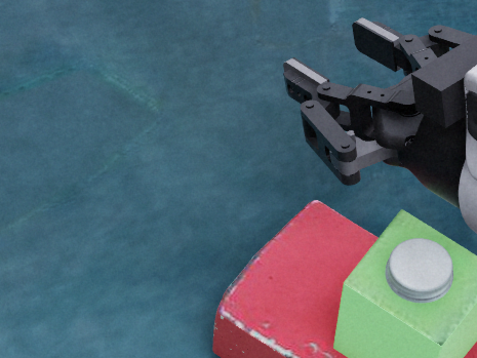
depth at the green cube (m) = 1.59
breadth of the bottle cap (m) = 0.04
the bottle cap camera depth (m) = 1.59
